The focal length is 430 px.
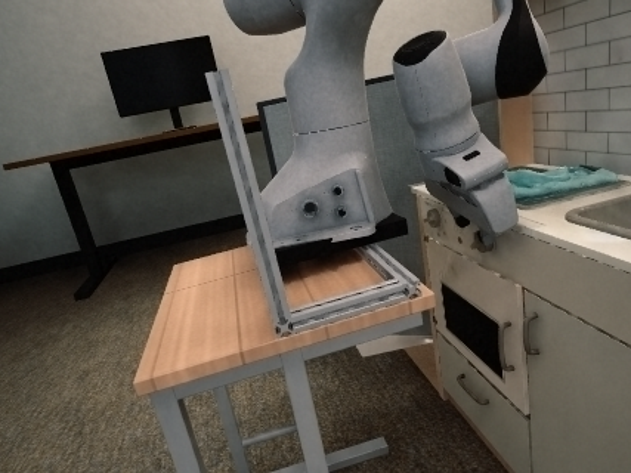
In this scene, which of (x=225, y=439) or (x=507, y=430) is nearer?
(x=507, y=430)

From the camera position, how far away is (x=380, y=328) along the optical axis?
472mm

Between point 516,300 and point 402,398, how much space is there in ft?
1.79

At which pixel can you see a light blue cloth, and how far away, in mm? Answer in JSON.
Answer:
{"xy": [550, 179], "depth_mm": 725}

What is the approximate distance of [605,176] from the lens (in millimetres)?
685

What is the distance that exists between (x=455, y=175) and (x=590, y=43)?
419 mm

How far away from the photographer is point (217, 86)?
0.37m

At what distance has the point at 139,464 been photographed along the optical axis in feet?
3.36

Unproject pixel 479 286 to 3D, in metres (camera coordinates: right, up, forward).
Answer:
(0.277, -0.084, 0.731)

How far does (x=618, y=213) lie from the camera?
593 millimetres

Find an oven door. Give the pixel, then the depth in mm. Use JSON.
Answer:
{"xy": [492, 300], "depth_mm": 698}

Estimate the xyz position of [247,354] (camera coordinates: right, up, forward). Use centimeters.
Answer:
(-6.9, -11.9, 43.8)

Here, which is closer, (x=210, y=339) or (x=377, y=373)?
(x=210, y=339)

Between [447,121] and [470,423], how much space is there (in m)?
0.70

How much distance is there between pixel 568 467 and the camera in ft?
2.01

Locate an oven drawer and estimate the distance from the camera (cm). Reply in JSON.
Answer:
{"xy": [486, 414], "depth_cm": 82.9}

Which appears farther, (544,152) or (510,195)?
(544,152)

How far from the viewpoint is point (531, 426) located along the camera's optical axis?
684 millimetres

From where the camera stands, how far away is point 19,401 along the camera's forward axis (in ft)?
4.57

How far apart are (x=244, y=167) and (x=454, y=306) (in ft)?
1.98
